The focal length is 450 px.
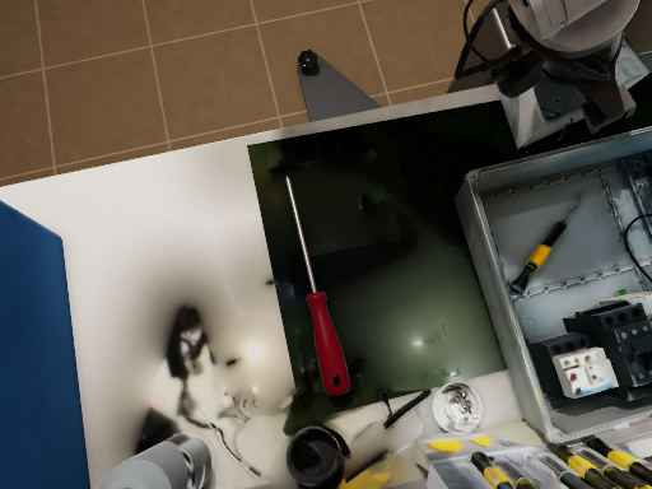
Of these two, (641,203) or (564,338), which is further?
(641,203)

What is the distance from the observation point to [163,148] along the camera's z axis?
4.798ft

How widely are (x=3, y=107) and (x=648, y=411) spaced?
1.858 metres

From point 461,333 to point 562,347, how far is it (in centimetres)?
10.2

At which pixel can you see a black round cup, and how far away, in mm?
[316,466], 477 mm

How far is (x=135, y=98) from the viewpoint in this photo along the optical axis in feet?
4.935

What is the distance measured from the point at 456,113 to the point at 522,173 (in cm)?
12.8

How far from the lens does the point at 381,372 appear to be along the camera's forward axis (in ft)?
1.641

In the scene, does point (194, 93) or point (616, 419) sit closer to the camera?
point (616, 419)

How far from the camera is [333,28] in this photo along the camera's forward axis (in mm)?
1566

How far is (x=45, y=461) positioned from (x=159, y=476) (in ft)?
0.433

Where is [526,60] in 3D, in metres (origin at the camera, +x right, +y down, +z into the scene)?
(0.186, -0.171, 0.416)

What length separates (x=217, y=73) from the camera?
5.007ft

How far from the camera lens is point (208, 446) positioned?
48.3 centimetres

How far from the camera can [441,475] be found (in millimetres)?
397

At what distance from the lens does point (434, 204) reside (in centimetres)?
54.5

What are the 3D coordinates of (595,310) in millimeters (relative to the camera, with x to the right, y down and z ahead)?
(273, 67, 454)

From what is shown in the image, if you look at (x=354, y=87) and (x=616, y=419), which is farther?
(x=354, y=87)

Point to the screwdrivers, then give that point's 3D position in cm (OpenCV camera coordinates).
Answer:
[637,465], at (25.2, 17.8, 36.1)

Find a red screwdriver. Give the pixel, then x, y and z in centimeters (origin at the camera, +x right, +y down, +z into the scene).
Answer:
(336, 362), at (1.1, 12.5, 47.5)
